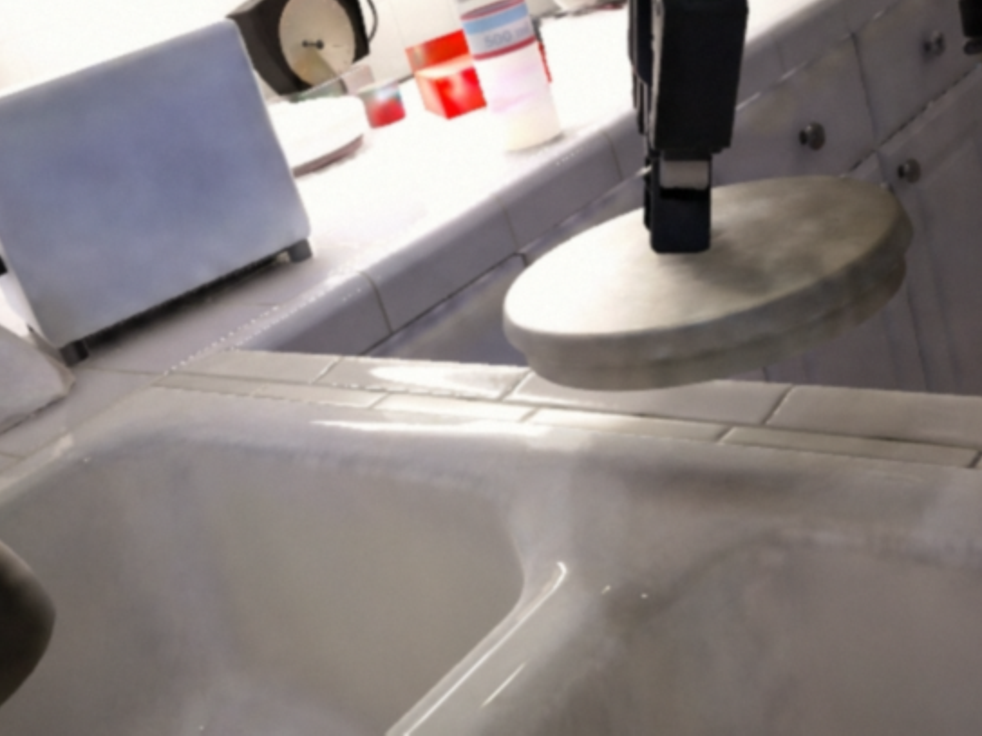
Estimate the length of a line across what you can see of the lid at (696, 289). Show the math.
Physical size: about 14.8 cm
Edge pixels: (510, 342), (913, 228)
Apparent size = sqrt((913 - 510)^2 + (342 - 228)^2) = 419 px
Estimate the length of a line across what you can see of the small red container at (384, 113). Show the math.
Physical size: about 5.3 cm
Edge pixels: (375, 83), (389, 124)
Apparent size = sqrt((389 - 375)^2 + (124 - 83)^2) = 43 px
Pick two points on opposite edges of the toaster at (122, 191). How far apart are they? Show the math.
Physical size: about 19.2 cm
Edge pixels: (75, 65), (164, 305)
Apparent size = sqrt((164 - 75)^2 + (305 - 65)^2) = 256 px
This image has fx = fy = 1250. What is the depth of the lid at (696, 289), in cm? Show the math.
Distance = focal length * physical size / apparent size = 1250 * 14.8 / 419 = 44.2 cm
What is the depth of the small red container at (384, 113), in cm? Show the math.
Distance = focal length * physical size / apparent size = 1250 * 5.3 / 43 = 154.1 cm
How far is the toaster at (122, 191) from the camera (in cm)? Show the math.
Distance = focal length * physical size / apparent size = 1250 * 19.2 / 256 = 93.8 cm
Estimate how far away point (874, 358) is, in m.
1.55
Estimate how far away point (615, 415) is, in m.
0.59
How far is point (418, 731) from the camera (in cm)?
45.5
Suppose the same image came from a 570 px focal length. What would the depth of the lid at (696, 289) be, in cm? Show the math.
Distance = focal length * physical size / apparent size = 570 * 14.8 / 419 = 20.1 cm
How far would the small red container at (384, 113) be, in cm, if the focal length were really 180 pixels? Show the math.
Distance = focal length * physical size / apparent size = 180 * 5.3 / 43 = 22.2 cm
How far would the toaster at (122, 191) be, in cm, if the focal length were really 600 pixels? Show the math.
Distance = focal length * physical size / apparent size = 600 * 19.2 / 256 = 45.0 cm
